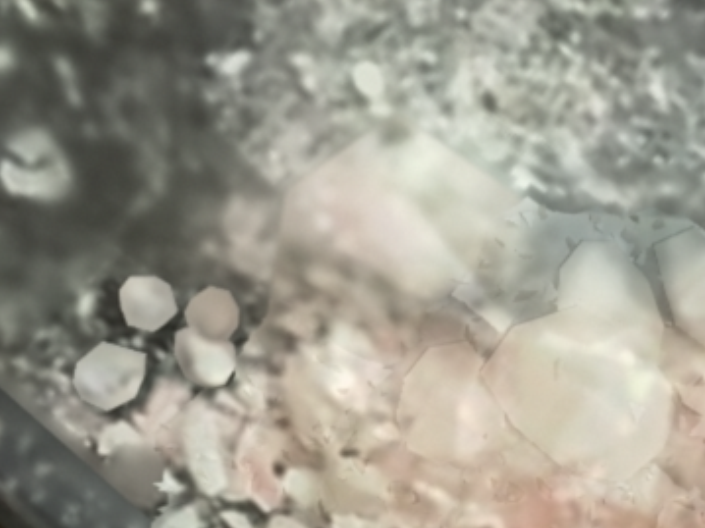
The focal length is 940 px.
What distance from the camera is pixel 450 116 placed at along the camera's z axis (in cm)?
20.7

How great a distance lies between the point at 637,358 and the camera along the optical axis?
0.208m

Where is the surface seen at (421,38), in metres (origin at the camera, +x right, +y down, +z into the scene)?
(0.016, -0.048, 0.204)

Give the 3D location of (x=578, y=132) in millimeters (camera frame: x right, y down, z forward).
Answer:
(50, -29, 204)

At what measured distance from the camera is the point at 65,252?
0.225m

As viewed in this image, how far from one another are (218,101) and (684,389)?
123 mm

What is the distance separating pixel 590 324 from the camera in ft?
0.678

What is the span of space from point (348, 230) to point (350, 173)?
1.3cm

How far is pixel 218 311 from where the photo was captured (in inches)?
8.75

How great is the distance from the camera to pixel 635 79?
20.0 cm

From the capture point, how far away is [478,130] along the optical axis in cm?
20.7

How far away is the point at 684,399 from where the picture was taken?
20.9cm

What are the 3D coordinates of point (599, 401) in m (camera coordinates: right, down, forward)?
(0.057, 0.032, 0.211)

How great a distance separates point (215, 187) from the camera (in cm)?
21.7
